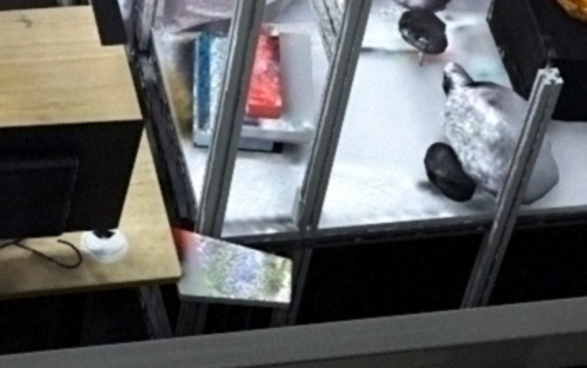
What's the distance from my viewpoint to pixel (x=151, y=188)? approximately 4.54 m
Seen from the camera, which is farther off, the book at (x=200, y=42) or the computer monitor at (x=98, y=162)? the book
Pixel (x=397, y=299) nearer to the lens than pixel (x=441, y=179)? no
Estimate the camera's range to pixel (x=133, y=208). approximately 4.50 m
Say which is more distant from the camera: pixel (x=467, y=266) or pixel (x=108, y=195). pixel (x=467, y=266)
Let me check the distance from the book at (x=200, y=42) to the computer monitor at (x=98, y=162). approximately 0.79 m
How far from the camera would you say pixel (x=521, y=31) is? approximately 4.83 m
